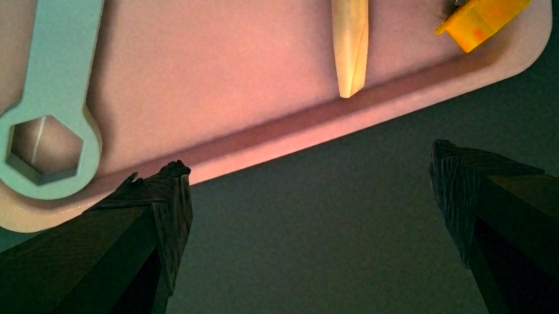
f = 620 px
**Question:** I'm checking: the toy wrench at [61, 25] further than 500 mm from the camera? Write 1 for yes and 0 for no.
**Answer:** 0

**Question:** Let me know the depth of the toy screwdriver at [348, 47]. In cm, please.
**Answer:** Roughly 21.1 cm from the viewpoint.

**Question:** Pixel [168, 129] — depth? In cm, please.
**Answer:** Its depth is about 23.4 cm.

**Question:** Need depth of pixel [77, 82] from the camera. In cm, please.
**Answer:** 21.2 cm from the camera.

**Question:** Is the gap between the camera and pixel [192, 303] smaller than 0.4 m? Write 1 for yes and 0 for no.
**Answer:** 1

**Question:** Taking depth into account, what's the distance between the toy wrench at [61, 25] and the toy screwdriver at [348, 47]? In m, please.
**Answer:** About 0.095 m, straight-line.

